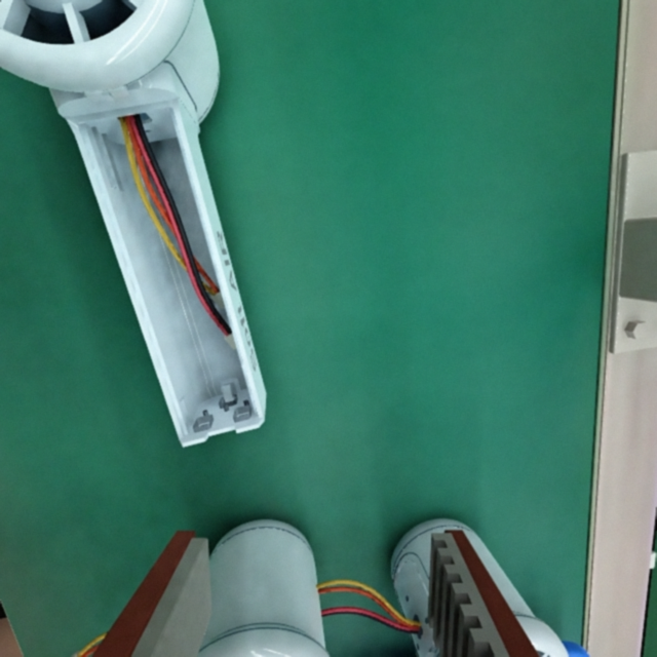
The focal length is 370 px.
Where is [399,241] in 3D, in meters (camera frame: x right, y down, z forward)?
(0.031, -0.037, 0.156)

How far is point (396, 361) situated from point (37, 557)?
18.4cm

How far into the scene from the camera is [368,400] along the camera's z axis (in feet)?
0.558

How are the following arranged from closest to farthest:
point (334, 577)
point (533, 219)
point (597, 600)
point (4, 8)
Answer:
point (4, 8) < point (533, 219) < point (334, 577) < point (597, 600)

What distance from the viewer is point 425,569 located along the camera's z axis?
16.4cm

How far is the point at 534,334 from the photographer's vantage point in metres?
0.175

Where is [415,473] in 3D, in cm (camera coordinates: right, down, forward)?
(4.3, 7.3, 18.2)

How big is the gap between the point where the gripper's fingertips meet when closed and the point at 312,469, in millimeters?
99

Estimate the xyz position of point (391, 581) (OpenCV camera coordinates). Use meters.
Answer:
(0.034, 0.135, 0.195)

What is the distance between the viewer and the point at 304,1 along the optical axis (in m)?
0.132

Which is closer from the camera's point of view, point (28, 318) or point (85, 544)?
point (28, 318)

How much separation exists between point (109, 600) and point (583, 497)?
249 mm

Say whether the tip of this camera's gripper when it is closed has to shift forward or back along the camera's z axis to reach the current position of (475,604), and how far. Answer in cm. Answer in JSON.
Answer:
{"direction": "back", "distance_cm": 1.8}

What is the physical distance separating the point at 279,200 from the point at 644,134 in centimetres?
16.2

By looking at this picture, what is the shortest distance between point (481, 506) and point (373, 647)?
10.1cm

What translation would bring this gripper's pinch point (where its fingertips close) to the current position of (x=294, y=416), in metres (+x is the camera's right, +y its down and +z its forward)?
(-0.014, -0.011, 0.091)

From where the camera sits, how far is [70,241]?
13.8 cm

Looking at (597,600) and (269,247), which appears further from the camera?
(597,600)

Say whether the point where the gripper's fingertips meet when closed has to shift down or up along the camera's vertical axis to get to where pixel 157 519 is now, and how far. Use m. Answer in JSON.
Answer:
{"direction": "down", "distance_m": 0.037}

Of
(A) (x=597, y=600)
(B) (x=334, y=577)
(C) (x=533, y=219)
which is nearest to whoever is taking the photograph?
(C) (x=533, y=219)

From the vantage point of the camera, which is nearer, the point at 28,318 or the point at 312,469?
the point at 28,318

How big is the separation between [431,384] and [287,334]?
72 millimetres

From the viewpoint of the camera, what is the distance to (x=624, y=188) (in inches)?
6.34

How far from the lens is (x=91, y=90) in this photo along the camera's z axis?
0.081m

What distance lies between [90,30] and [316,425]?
0.491 feet

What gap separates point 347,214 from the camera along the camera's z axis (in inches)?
5.93

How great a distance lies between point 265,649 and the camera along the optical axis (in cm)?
11.5
